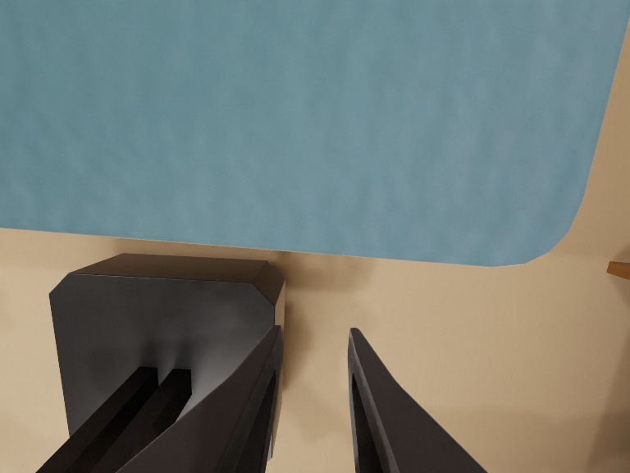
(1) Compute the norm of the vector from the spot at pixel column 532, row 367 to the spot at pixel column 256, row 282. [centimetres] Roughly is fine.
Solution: 104 centimetres
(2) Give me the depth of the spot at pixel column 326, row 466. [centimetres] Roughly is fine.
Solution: 113 centimetres
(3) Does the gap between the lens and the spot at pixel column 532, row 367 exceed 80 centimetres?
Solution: Yes
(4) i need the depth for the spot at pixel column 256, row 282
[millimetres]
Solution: 759 millimetres
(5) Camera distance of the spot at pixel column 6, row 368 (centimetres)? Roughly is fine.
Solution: 108 centimetres
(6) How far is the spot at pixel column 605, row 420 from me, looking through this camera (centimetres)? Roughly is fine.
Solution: 106 centimetres
